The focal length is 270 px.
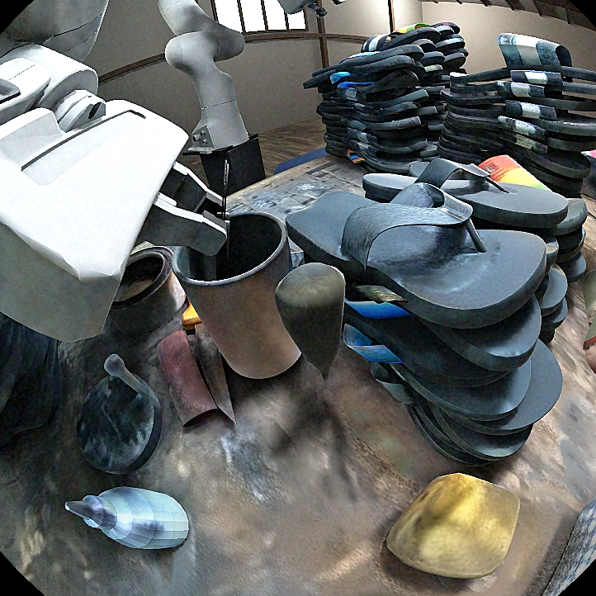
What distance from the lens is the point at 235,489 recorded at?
165 mm

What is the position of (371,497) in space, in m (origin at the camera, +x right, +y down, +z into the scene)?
(0.051, 0.140, 0.151)

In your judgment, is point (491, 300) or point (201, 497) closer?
point (491, 300)

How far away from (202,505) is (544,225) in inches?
12.74

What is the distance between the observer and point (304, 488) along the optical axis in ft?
0.53

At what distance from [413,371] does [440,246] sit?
7.2 centimetres

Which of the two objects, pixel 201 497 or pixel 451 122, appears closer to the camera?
pixel 201 497

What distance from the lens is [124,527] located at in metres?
0.09

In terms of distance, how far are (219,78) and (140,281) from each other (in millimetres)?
636

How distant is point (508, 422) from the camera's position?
11.7cm

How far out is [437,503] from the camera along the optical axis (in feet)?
0.37

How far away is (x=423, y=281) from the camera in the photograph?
0.12 m

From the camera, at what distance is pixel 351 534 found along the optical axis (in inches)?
5.29

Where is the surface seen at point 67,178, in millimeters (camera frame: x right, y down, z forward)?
(-82, -42, 66)

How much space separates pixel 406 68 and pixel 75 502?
58.4 cm

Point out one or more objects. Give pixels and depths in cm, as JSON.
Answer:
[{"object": "mottled round lid", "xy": [108, 434], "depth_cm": 17.9}, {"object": "white squeeze bottle", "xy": [130, 523], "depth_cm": 9.6}, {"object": "yellow block", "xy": [453, 525], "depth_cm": 10.0}, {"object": "maroon roll", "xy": [180, 355], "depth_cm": 22.9}]

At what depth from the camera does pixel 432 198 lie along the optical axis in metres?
0.15

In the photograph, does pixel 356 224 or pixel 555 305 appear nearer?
pixel 356 224
